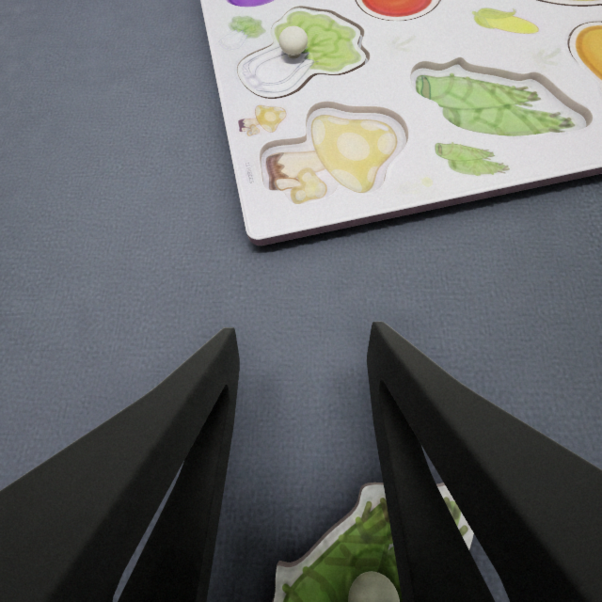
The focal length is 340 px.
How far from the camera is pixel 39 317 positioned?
137 millimetres

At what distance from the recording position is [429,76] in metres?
0.165

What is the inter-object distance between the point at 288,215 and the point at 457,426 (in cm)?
10.8

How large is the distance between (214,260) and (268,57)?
109 mm

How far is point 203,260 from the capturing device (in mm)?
142

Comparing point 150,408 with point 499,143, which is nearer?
point 150,408

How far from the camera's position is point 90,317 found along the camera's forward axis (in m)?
0.136

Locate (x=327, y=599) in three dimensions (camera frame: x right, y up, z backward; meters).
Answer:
(0.008, -0.089, -0.101)

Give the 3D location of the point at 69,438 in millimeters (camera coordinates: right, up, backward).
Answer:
(-83, -49, -121)

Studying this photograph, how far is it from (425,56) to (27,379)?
22.4 cm

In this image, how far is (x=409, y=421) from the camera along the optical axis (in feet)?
0.195

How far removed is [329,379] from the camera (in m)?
0.125

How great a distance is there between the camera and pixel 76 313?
0.137 meters

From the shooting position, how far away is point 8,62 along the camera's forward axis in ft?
0.606

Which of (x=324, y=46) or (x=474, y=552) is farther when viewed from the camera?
(x=324, y=46)

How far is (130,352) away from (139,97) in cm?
13.2

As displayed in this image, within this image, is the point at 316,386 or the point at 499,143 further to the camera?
the point at 499,143
